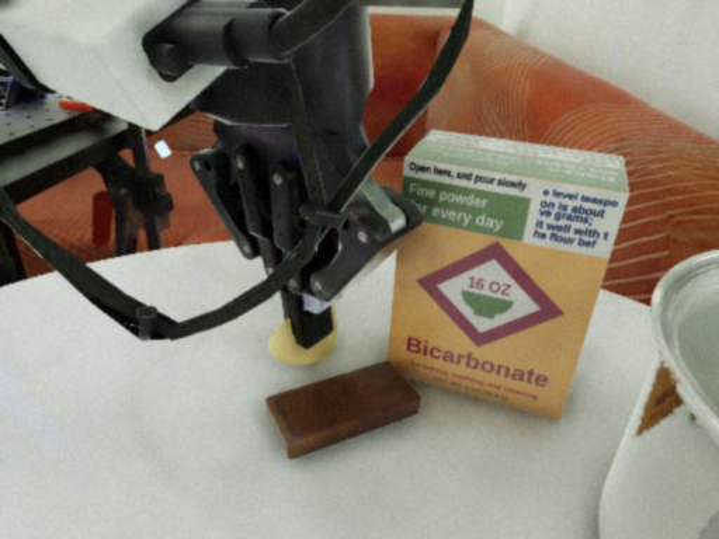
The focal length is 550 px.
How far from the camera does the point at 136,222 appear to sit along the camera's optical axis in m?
0.614

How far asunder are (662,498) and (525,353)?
9.9 centimetres

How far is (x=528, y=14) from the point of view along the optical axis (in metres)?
1.247

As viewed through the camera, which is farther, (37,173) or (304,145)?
(37,173)

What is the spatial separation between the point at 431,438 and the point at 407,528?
0.049m

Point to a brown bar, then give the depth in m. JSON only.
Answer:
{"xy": [364, 410], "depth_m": 0.255}

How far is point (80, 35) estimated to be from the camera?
0.333 feet

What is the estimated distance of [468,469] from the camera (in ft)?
0.794

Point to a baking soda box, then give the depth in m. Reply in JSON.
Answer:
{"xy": [523, 333], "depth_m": 0.254}

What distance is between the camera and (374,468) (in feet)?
0.788

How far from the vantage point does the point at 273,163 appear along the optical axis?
0.232 meters

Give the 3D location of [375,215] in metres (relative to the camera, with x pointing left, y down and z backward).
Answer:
(-0.006, -0.020, -0.209)

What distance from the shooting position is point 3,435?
246 millimetres

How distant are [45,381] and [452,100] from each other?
3.216 ft

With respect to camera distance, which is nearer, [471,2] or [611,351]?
[471,2]

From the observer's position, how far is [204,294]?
0.353 metres

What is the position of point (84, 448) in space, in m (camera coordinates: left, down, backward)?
(0.120, 0.078, -0.242)

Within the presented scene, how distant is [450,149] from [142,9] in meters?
0.168

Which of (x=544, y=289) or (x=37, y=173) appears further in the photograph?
(x=37, y=173)
